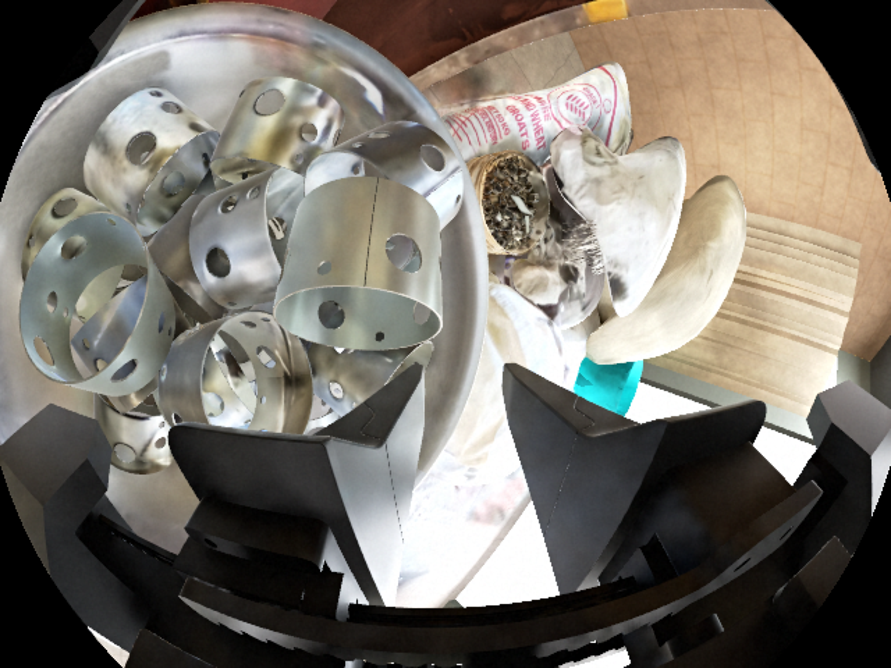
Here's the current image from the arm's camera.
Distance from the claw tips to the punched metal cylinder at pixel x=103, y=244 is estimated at 26 cm.
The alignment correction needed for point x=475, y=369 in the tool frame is 3 cm to the right and 9 cm down.
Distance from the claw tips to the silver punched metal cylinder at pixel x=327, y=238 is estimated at 10 cm.
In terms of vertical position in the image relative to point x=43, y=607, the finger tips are further up.
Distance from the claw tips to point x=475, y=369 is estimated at 20 cm.
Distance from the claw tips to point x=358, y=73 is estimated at 23 cm.
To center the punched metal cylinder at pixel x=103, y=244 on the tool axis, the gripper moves 24 cm to the left and 7 cm up.
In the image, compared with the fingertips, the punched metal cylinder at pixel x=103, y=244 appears higher.
